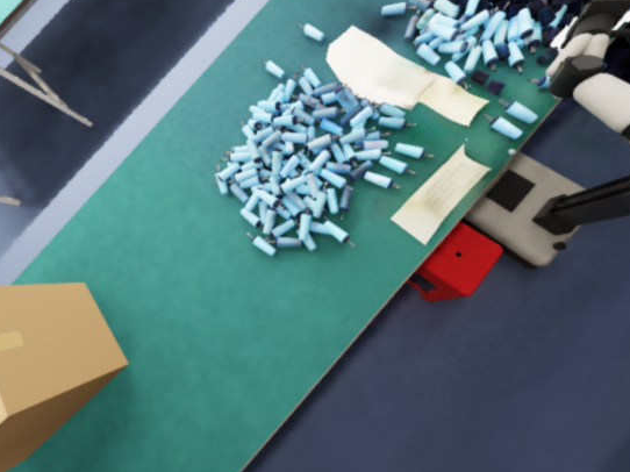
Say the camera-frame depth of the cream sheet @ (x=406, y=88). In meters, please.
0.909
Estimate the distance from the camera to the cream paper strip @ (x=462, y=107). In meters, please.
0.881
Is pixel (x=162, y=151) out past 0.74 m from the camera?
Yes.
